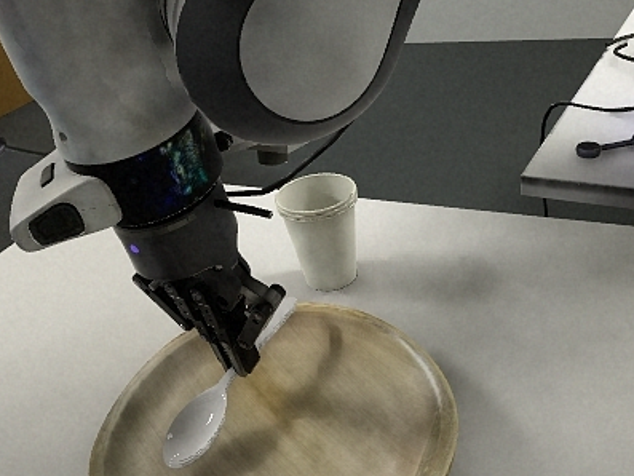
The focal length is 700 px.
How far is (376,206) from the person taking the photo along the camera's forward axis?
818mm

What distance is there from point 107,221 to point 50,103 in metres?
0.08

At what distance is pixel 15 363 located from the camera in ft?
2.23

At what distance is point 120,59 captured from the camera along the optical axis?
1.117 feet

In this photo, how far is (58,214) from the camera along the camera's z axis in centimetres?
39.2

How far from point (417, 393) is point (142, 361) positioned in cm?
26.7

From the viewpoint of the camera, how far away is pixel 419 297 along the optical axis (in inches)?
25.98

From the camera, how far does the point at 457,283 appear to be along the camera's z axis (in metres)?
0.67

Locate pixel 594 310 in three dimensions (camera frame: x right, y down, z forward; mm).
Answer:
(235, 61, 605)

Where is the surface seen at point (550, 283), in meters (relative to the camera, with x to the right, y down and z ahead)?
(0.211, 0.041, 0.645)

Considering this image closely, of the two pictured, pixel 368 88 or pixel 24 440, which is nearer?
pixel 368 88

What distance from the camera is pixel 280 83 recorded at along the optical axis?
11.10 inches

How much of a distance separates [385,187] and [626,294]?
1.80 metres

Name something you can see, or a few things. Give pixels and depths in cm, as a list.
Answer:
- white cup (320, 229): 64.4 cm
- white plastic spoon (178, 443): 50.6 cm

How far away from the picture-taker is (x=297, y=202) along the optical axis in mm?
697

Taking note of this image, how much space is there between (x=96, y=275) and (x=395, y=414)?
424 millimetres

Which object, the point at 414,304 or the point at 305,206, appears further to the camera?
the point at 305,206

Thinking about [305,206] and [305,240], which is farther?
[305,206]
